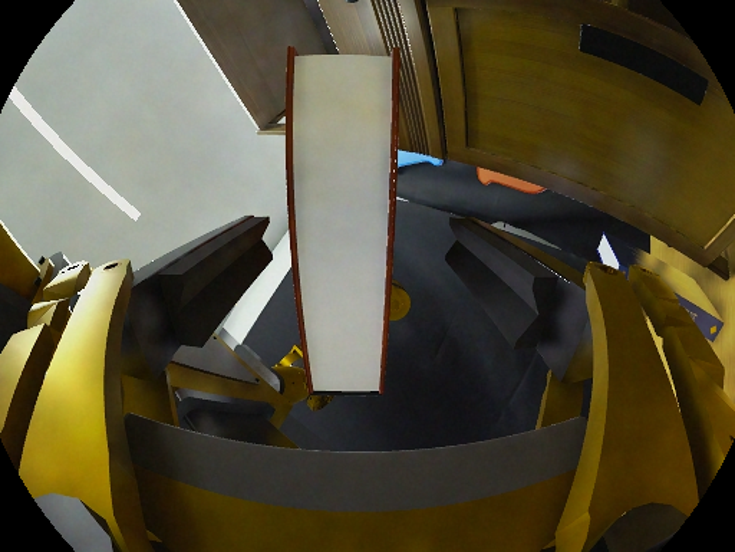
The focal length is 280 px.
(1) Tell me the distance from the viewpoint to the red book at 333,196. Give it in cm.
Solution: 9.8 centimeters.
(2) Tell me which of point 185,214 and point 498,0 is more distant from the lens.
Solution: Point 185,214.
(3) how far away is point 375,335 from the camera in this shot
Give it in cm.
Solution: 12.4 centimeters.
(4) Checking: how far is point 299,265 from my camera right now, in cm?
Solution: 10.8 centimeters.
